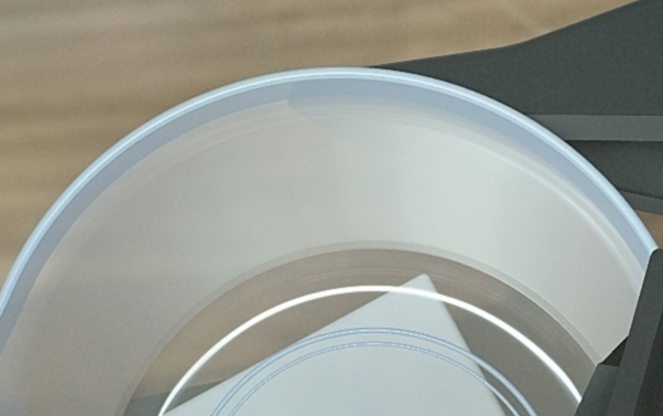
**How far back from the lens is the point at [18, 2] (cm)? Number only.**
62.5

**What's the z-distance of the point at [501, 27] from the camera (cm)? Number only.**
62.0

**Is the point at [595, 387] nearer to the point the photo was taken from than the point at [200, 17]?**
yep

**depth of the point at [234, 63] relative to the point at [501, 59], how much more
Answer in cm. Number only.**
16.2

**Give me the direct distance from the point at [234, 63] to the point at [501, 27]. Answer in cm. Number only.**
3.8

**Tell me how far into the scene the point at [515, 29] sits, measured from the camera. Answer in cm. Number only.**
62.0

